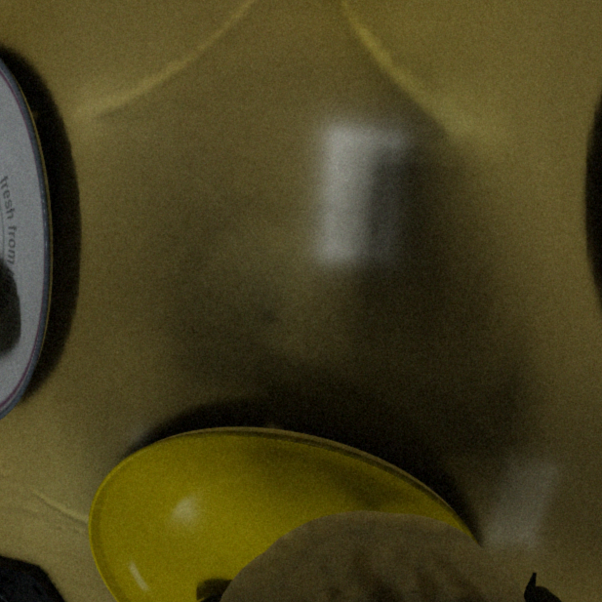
<question>depth of point (224,455)</question>
<answer>~180 millimetres</answer>
<question>what depth is point (149,597) at</question>
<answer>~211 millimetres</answer>
<question>Estimate depth: point (24,315).</question>
<answer>~176 millimetres</answer>
